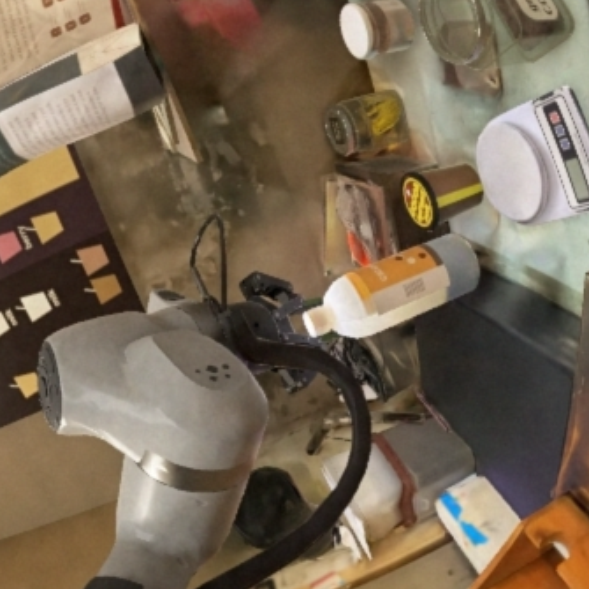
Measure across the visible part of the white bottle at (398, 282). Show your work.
Real span ≈ 7.7 cm
Opposite edges: (388, 257), (413, 316)
Span in pixels = √((413 - 388)² + (316 - 257)²) = 64 px
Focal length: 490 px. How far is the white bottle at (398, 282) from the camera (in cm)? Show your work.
Distance = focal length × real span / span in pixels = 490 × 7.7 / 64 = 59.0 cm
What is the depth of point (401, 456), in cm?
87.2
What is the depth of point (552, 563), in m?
0.550
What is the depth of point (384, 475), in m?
0.853
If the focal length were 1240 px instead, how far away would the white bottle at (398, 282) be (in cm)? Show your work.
Distance = focal length × real span / span in pixels = 1240 × 7.7 / 64 = 149.2 cm
